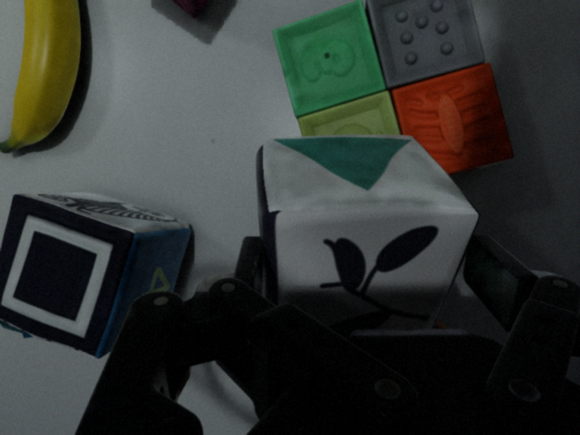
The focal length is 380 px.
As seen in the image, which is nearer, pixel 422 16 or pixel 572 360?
pixel 422 16

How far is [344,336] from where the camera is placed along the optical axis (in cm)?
17.1

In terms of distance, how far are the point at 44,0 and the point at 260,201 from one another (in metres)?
0.246

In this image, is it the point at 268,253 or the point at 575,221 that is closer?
the point at 268,253

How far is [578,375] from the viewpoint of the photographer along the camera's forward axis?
0.830 ft

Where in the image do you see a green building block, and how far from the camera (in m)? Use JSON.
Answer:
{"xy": [332, 75], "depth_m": 0.223}

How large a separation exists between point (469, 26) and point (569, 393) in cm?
19.6

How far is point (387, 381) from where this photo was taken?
74 millimetres

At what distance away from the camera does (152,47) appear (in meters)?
0.293

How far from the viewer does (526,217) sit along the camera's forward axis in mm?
256

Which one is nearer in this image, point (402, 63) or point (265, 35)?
point (402, 63)

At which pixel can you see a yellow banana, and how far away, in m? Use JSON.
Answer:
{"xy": [30, 124], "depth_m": 0.277}

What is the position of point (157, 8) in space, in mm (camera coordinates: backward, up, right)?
(-292, 159, -101)

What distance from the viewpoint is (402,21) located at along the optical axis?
217 millimetres

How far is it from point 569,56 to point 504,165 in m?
0.080

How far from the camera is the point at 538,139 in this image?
25.4cm

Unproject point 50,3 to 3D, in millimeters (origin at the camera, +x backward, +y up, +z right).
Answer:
(-269, 150, -167)

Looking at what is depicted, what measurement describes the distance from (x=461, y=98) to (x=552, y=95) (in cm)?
8.8

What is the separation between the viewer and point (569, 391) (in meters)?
0.080
